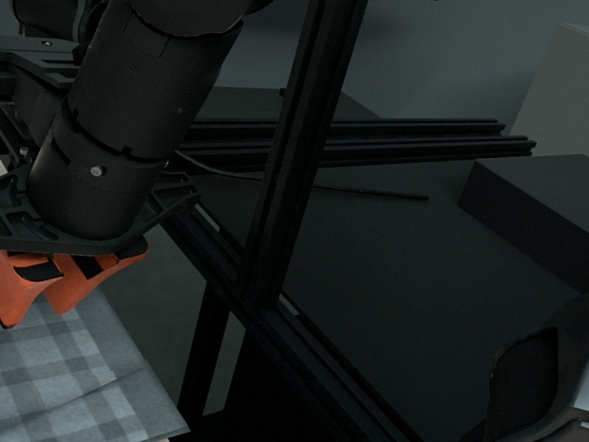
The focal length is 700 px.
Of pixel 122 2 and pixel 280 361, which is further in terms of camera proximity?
pixel 280 361

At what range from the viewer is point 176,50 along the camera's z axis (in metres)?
0.288

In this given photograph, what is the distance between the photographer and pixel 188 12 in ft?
0.891

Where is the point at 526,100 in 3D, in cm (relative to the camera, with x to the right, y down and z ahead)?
(71.0, -36.9, 214.8)

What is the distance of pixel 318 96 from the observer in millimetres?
531

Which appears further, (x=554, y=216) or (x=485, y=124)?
(x=485, y=124)

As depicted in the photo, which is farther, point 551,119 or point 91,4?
point 551,119

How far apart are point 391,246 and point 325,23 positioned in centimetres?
34.7

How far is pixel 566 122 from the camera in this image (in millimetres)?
2043

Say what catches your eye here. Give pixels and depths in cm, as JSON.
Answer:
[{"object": "long thin rod", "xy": [360, 191], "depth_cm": 88.0}]

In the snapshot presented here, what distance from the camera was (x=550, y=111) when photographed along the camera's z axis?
208.4cm

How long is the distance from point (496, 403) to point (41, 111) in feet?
0.839

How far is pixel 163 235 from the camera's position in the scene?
2100 mm

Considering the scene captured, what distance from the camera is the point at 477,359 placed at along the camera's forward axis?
641 millimetres

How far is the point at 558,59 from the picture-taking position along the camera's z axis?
2048 mm

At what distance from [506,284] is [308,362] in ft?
1.003

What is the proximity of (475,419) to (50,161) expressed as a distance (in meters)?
0.401

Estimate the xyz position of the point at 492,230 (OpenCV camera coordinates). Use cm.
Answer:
(25.4, 1.2, 90.1)
